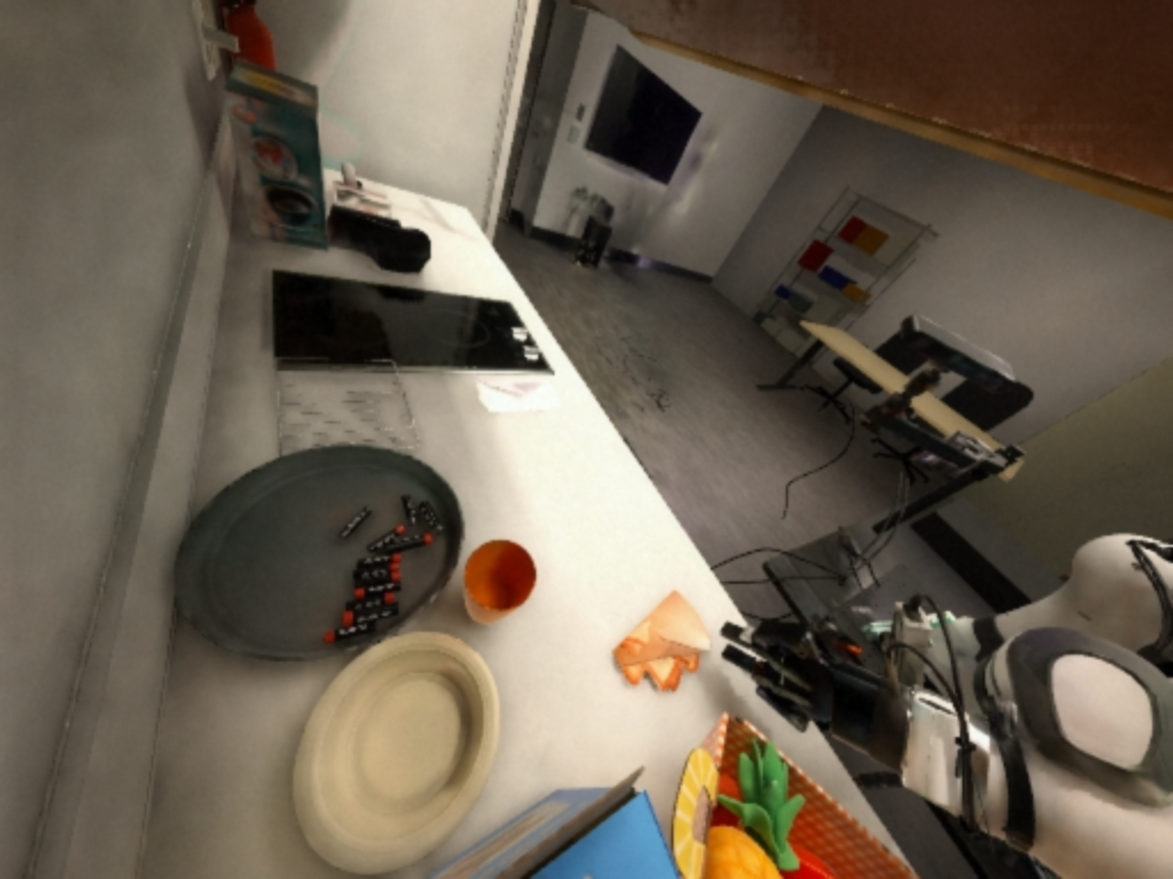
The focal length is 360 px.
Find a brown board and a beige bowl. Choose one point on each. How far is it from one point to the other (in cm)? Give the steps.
Brown board: pixel (1061, 175), depth ≈ 11.8 cm
Beige bowl: pixel (365, 779), depth ≈ 29.8 cm
Gap in the image plane ≈ 50.5 cm
Depth gap = 29.8 - 11.8 = 18.0 cm
Distance = √(gap in the image plane² + depth gap²) = √(50.5² + 18.0²) = 53.6 cm
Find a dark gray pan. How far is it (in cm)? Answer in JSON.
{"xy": [271, 536], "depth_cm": 38.7}
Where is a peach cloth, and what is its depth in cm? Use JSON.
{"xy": [670, 637], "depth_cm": 47.8}
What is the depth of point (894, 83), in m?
0.123
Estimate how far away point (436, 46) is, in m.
1.082
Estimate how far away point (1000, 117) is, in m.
0.109
